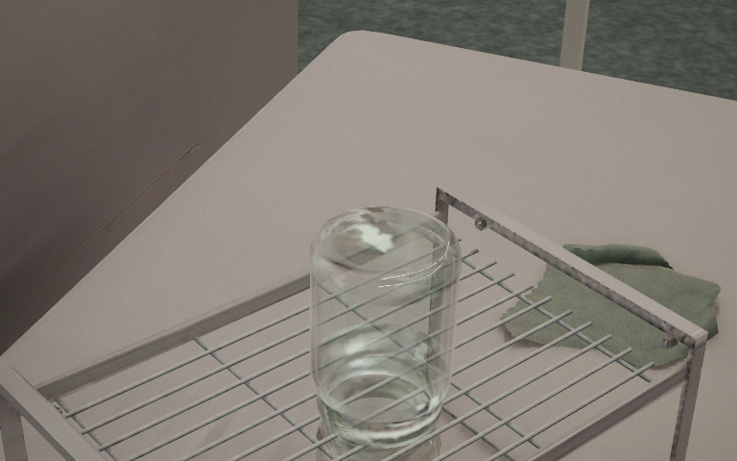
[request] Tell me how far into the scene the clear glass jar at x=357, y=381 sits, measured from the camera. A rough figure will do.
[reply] 0.72 m
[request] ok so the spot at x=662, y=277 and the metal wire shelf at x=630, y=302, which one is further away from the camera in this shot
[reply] the spot at x=662, y=277
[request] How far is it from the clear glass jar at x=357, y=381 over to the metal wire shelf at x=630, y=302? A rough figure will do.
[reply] 0.20 m
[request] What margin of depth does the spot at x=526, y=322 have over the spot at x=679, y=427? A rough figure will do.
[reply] 0.27 m
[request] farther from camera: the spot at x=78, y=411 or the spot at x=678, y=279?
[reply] the spot at x=678, y=279
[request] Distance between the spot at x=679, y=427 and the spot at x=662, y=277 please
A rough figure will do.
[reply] 0.33 m
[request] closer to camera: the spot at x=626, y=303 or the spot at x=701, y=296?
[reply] the spot at x=626, y=303
